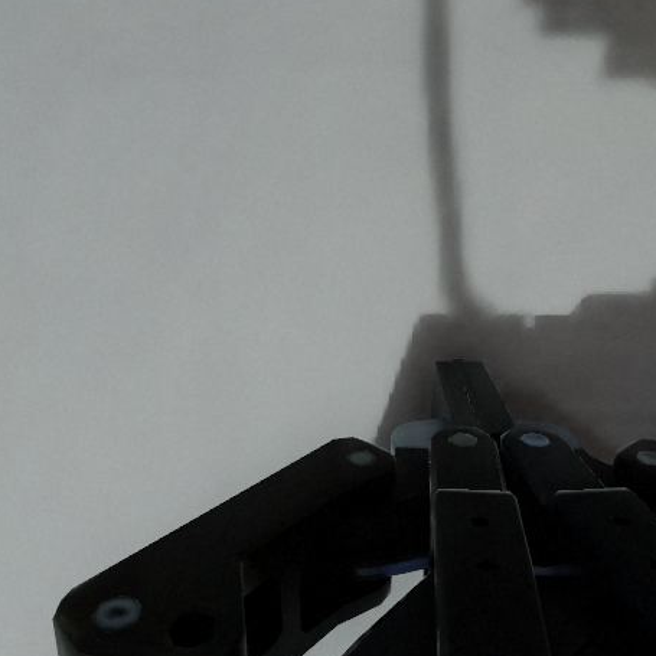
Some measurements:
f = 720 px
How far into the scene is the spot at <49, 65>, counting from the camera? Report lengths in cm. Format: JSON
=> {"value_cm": 22.4}
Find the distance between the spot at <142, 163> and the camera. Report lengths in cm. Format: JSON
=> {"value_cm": 20.9}
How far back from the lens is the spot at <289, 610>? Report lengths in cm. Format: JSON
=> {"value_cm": 10.7}
